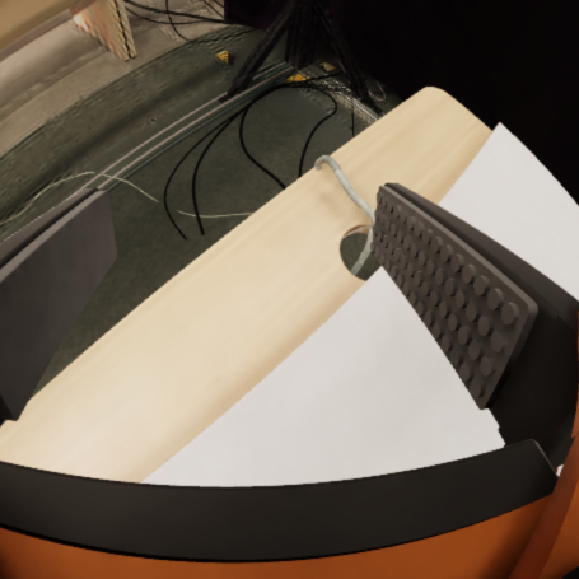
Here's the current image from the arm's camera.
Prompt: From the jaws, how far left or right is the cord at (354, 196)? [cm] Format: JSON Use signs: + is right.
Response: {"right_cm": 8.3}

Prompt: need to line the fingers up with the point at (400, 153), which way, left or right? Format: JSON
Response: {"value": "right"}

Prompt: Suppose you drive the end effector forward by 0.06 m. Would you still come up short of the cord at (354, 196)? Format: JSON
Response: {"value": true}

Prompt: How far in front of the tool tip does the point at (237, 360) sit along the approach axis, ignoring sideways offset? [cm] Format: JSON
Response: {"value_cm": 8.2}

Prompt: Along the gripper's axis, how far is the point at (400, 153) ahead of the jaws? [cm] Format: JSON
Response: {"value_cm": 22.0}

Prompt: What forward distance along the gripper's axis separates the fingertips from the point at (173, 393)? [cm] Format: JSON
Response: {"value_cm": 6.5}

